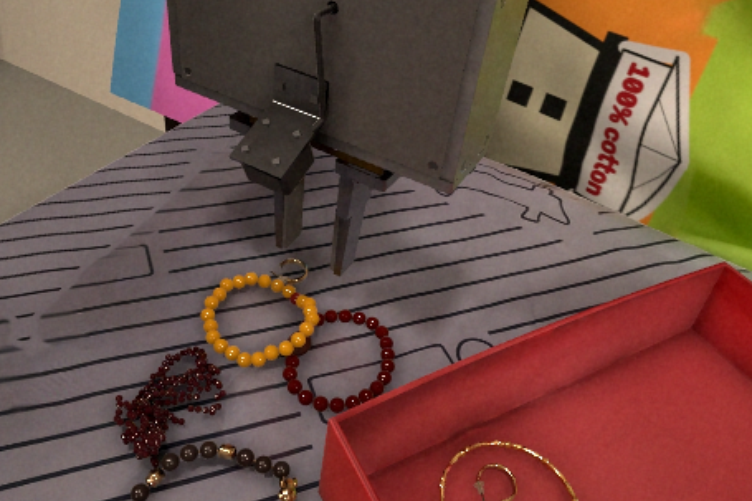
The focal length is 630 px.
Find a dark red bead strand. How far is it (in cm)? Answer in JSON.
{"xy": [141, 452], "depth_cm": 26.7}
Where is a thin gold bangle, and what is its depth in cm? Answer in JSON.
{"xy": [549, 467], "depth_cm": 28.7}
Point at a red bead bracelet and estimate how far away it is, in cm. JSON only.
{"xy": [364, 397], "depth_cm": 30.9}
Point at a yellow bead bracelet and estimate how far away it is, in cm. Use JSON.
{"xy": [245, 359], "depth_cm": 31.9}
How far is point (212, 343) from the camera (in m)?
0.33
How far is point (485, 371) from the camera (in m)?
0.28
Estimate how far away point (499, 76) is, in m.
0.26
